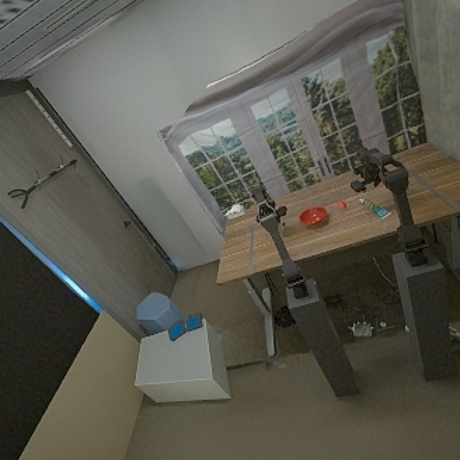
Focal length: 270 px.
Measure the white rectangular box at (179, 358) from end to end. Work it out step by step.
Physical size ~ 68.0 cm
Endpoints: (137, 363), (222, 354)
Size in the image = sqrt((222 - 137)**2 + (363 - 354)**2) = 85 px
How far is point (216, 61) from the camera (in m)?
2.160
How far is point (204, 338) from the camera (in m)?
2.073
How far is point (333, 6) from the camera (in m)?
1.926
